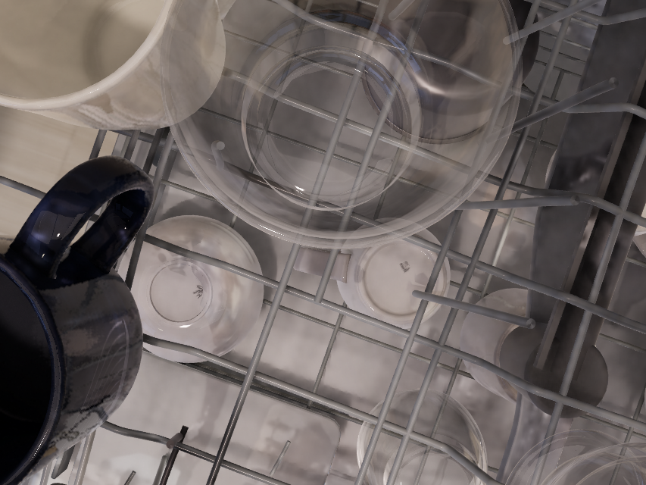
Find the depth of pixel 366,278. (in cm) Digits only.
56

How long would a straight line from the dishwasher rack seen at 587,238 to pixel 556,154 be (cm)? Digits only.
8

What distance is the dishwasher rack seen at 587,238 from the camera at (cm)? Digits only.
35

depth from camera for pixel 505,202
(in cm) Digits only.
31

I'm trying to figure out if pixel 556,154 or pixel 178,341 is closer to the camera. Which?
pixel 556,154

